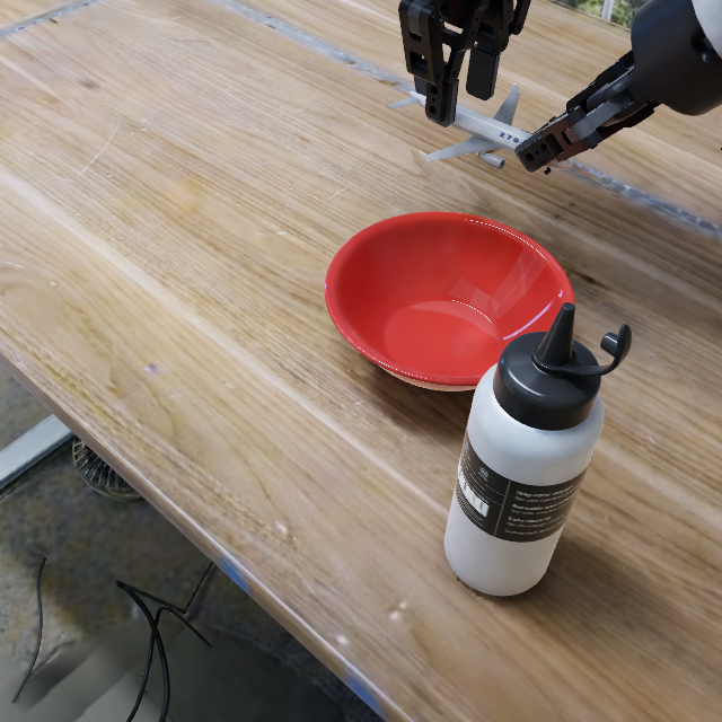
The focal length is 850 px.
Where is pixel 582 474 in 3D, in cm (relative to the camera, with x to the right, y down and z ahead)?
(10.4, 5.3, 39.8)

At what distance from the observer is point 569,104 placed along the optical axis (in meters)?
0.552

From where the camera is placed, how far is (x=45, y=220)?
26.81 inches

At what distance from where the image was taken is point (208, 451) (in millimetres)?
534

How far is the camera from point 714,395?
22.85 inches

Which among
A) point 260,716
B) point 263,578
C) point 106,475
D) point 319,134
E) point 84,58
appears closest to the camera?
point 263,578

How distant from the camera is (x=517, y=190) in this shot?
28.75 inches

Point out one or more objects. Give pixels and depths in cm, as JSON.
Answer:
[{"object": "white bottle", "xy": [521, 492], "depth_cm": 39.3}, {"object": "red bowl", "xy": [433, 314], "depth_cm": 61.5}, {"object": "white toy airplane", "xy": [467, 123], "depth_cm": 63.0}]

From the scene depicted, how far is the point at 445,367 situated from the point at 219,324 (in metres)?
0.165

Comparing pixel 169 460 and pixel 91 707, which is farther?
pixel 91 707

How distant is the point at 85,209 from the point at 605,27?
606 millimetres

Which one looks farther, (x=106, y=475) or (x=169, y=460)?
(x=106, y=475)

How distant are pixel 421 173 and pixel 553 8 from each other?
0.365m

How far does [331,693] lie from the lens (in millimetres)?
1298

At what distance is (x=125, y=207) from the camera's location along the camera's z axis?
0.696 meters

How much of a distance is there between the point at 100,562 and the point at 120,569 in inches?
1.44

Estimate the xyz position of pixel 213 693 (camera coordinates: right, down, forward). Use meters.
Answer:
(-0.225, 0.507, 1.292)

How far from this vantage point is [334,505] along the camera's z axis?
0.511 m
